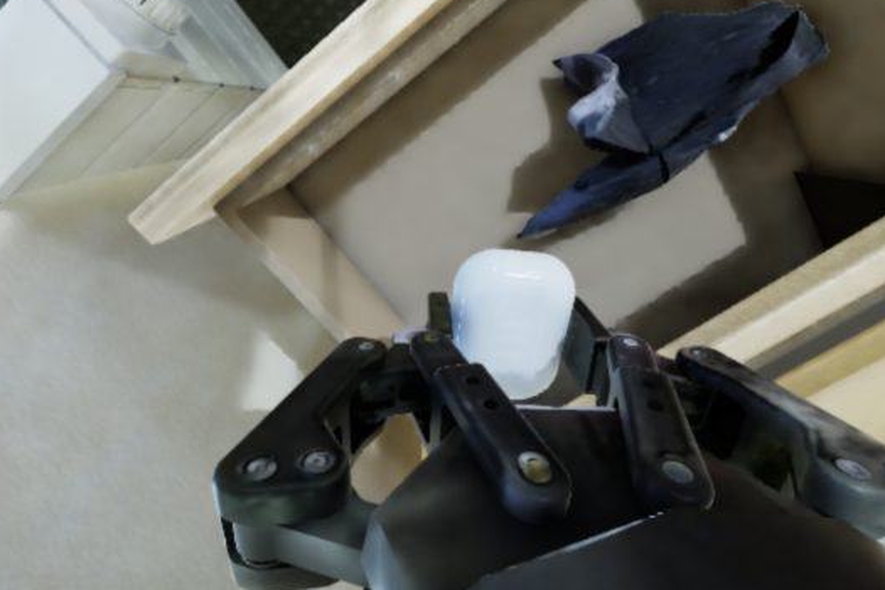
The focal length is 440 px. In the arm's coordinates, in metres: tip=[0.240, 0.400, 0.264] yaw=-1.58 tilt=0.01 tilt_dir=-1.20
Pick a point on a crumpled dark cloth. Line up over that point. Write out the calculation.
Crumpled dark cloth: at (658, 125)
Where the gripper would land: (465, 222)
Gap right in the image ≈ 0.099 m
Gap up in the image ≈ 0.074 m
Image right, in the arm's axes = (cos(yaw), sin(yaw)) = (cos(-1.58), sin(-1.58)) = (-0.009, -1.000)
Image up, in the arm's axes = (-sin(yaw), cos(yaw)) = (1.000, -0.009)
Move = gap right × image right + gap up × image up = 0.099 × (-0.009, -1.000) + 0.074 × (1.000, -0.009) = (0.073, -0.100) m
New position = tip + move = (0.240, 0.400) + (0.073, -0.100) = (0.313, 0.300) m
Distance to move = √(0.073² + (-0.100)²) = 0.124 m
Already lined up (within 0.02 m)? 0.124 ≥ 0.02, so no
